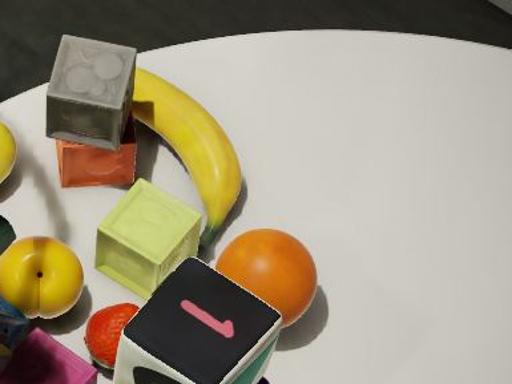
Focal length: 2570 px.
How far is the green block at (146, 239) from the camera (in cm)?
187.1
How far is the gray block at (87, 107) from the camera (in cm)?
185.3
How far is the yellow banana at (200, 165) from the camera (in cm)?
196.3
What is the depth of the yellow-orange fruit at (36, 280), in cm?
178.6
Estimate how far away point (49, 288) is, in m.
1.772
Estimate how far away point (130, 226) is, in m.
1.797
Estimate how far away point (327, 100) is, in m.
1.924
